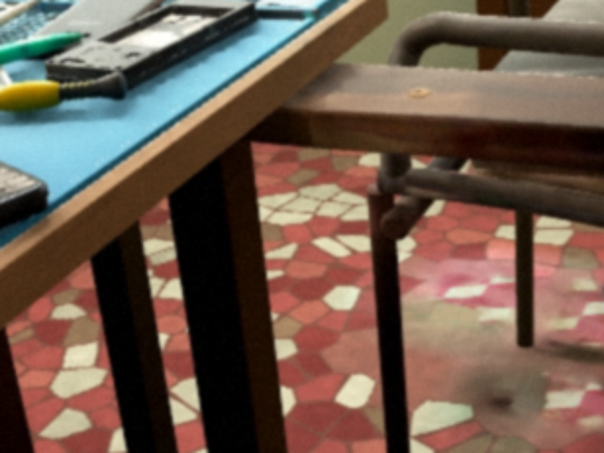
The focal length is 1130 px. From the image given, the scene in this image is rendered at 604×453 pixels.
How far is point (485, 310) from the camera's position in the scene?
5.872 feet

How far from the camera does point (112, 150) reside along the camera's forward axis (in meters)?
0.466

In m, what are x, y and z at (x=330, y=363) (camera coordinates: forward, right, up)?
(1.693, 0.042, -0.205)

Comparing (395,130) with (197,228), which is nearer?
(395,130)

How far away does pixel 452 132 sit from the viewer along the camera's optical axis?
0.535m

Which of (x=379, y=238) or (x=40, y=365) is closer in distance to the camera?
(x=379, y=238)

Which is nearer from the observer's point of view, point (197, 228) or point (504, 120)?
point (504, 120)

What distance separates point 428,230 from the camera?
6.745 ft

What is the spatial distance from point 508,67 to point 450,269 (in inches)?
30.14

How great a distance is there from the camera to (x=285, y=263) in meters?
1.990

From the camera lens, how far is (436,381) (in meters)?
1.629

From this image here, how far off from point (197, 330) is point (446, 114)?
236 mm

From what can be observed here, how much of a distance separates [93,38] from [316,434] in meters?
1.027

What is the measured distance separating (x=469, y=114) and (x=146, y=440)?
73.6cm

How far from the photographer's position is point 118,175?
44.4 cm

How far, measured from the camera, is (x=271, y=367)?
720 mm

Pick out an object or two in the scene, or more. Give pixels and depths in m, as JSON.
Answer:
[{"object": "opened black phone", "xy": [185, 36], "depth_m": 0.563}, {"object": "screwdriver", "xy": [0, 102], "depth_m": 0.511}, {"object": "white cable", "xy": [6, 12], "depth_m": 0.646}]

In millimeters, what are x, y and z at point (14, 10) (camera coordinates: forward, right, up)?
(652, -169, 127)
